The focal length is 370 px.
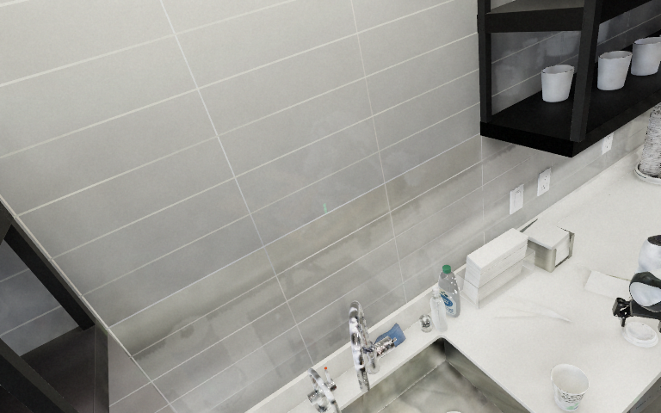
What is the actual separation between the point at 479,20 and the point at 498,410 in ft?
4.045

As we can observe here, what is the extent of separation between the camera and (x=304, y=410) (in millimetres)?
1223

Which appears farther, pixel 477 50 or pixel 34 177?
pixel 477 50

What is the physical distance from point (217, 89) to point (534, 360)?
4.010 ft

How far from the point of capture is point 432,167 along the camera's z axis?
1180mm

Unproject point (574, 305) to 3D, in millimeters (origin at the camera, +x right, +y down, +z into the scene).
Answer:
(865, 349, 1316)

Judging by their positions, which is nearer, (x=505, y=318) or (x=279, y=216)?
(x=279, y=216)

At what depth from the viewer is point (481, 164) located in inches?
51.01

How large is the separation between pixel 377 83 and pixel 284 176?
34.5cm

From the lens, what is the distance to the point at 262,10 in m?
0.769

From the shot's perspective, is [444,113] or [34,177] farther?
[444,113]

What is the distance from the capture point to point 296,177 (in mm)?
949

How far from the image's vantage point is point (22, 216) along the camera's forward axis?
2.264ft

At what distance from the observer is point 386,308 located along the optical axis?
4.321 ft

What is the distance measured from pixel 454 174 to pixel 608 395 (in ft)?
2.517

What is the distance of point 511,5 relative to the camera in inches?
40.91

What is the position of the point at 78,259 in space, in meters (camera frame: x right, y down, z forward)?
(-0.518, 0.109, 0.763)
